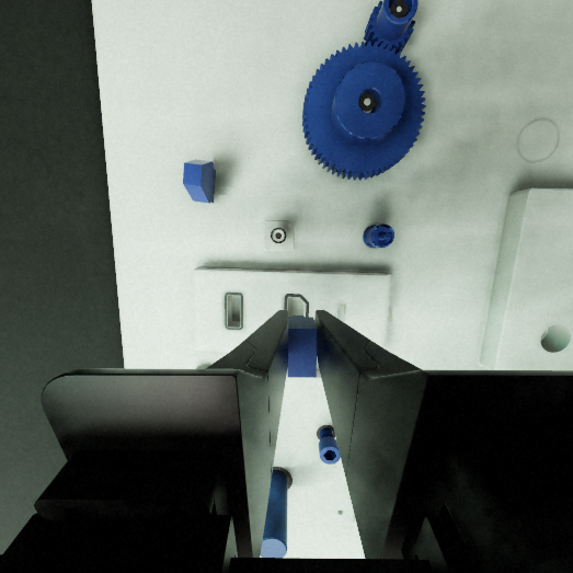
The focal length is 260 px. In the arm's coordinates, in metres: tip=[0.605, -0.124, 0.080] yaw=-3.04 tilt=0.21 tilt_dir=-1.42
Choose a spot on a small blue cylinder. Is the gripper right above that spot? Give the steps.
Small blue cylinder: pixel (384, 240)
Where the gripper would land: (295, 295)
Error right in the image ~ 0.047 m
Error up in the image ~ 0.034 m
Image right, in the arm's axes = (cos(yaw), sin(yaw)) = (cos(-3.04), sin(-3.04)) = (-0.995, -0.101)
Image up, in the arm's axes = (-sin(yaw), cos(yaw)) = (0.101, -0.995)
Move = error right * image right + error up * image up = 0.047 * (-0.995, -0.101) + 0.034 * (0.101, -0.995) = (-0.043, -0.039) m
Target = tip + move = (0.605, -0.124) + (-0.043, -0.039) = (0.562, -0.163) m
Distance to move = sqrt((-0.043)**2 + (-0.039)**2) = 0.058 m
Lined up (within 0.02 m)? 0.058 >= 0.02, so no
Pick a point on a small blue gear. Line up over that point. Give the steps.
Small blue gear: pixel (396, 34)
Where the gripper would land: (295, 295)
Error right in the image ~ 0.045 m
Error up in the image ~ 0.130 m
Image right, in the arm's axes = (cos(yaw), sin(yaw)) = (cos(-3.04), sin(-3.04)) = (-0.995, -0.101)
Image up, in the arm's axes = (-sin(yaw), cos(yaw)) = (0.101, -0.995)
Move = error right * image right + error up * image up = 0.045 * (-0.995, -0.101) + 0.130 * (0.101, -0.995) = (-0.032, -0.134) m
Target = tip + move = (0.605, -0.124) + (-0.032, -0.134) = (0.573, -0.258) m
Distance to move = sqrt((-0.032)**2 + (-0.134)**2) = 0.138 m
Lined up already (within 0.02 m)? 0.138 >= 0.02, so no
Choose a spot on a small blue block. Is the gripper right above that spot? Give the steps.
Small blue block: pixel (202, 183)
Where the gripper would land: (295, 295)
Error right in the image ~ -0.047 m
Error up in the image ~ 0.061 m
Image right, in the arm's axes = (cos(yaw), sin(yaw)) = (cos(-3.04), sin(-3.04)) = (-0.995, -0.101)
Image up, in the arm's axes = (-sin(yaw), cos(yaw)) = (0.101, -0.995)
Move = error right * image right + error up * image up = -0.047 * (-0.995, -0.101) + 0.061 * (0.101, -0.995) = (0.053, -0.056) m
Target = tip + move = (0.605, -0.124) + (0.053, -0.056) = (0.658, -0.180) m
Distance to move = sqrt(0.053**2 + (-0.056)**2) = 0.077 m
Lined up (within 0.02 m)? 0.077 >= 0.02, so no
